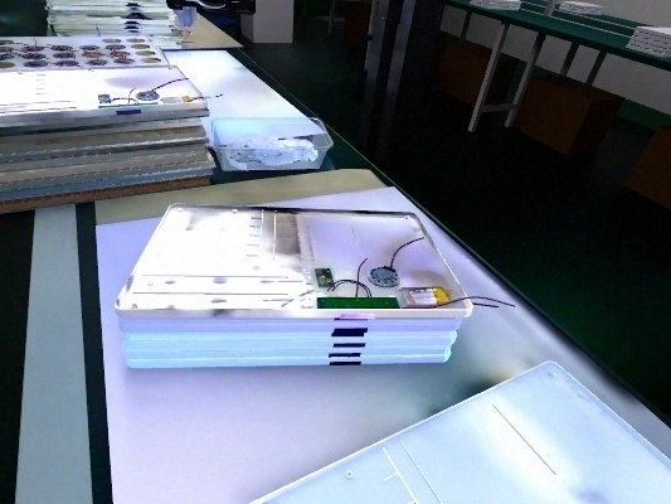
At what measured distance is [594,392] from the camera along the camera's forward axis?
366 millimetres

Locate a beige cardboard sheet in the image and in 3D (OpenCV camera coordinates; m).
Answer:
(151, 206), at (-0.236, -0.059, 0.530)

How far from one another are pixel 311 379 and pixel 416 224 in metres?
0.219

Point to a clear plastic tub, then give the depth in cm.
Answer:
[272, 158], 62.6 cm

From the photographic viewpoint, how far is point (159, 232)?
40.7cm

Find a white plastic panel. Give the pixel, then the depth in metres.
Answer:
[64,90], 0.543 metres

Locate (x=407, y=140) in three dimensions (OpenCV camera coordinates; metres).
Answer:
(0.186, -0.288, 1.062)

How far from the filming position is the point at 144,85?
0.588 m

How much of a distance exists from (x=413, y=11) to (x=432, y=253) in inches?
26.53

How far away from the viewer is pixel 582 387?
13.28 inches

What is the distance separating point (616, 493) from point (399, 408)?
5.97 inches

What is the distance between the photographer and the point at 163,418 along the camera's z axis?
0.307m

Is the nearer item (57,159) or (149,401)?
(149,401)

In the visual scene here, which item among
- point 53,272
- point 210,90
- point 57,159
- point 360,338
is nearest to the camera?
point 360,338

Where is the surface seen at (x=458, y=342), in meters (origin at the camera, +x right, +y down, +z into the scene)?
(0.119, 0.087, 0.396)

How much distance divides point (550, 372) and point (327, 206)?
0.334 meters

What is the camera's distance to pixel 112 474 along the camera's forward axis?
0.900 ft

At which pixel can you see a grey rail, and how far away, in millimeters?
(59, 326), 375 millimeters

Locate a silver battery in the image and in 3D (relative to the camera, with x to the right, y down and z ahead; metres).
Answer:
(408,292), at (0.063, 0.035, 0.351)

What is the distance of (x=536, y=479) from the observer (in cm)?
27.6

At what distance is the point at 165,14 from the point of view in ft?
3.489

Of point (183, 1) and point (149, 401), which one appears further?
point (183, 1)
